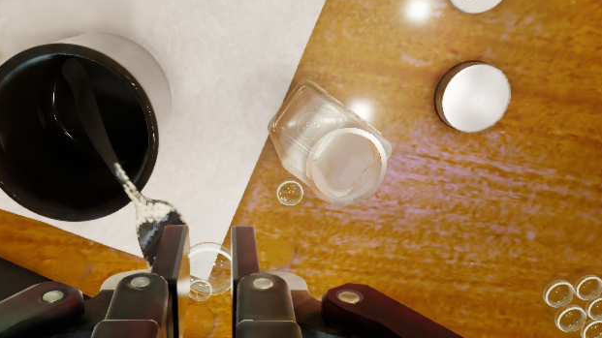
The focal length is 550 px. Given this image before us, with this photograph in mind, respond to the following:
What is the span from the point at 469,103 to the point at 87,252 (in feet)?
0.870

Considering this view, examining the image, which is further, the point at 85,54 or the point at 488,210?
the point at 488,210

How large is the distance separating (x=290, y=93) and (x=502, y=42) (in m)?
0.133

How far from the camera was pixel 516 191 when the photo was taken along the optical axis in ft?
1.279

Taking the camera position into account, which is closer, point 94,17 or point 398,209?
point 94,17

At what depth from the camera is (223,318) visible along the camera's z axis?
38.6cm

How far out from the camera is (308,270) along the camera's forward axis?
38.5 centimetres

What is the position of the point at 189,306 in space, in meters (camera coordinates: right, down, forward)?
(-0.080, 0.099, 0.379)

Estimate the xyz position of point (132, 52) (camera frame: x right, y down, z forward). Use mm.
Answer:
(-88, -60, 278)

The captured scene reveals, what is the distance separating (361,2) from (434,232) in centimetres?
16.3

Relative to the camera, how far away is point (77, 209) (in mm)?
252

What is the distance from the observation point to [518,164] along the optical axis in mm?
384

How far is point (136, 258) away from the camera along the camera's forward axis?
36.3 centimetres

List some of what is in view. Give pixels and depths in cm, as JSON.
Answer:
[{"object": "clear round disc", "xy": [216, 265], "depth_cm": 16.1}, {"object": "bottle lid", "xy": [470, 105], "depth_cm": 35.2}, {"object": "fork", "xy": [150, 216], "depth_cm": 23.9}]

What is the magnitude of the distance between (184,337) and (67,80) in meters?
0.200

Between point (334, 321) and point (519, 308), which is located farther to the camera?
point (519, 308)

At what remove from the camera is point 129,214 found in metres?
0.346

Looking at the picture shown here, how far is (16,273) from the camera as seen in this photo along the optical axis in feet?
1.119
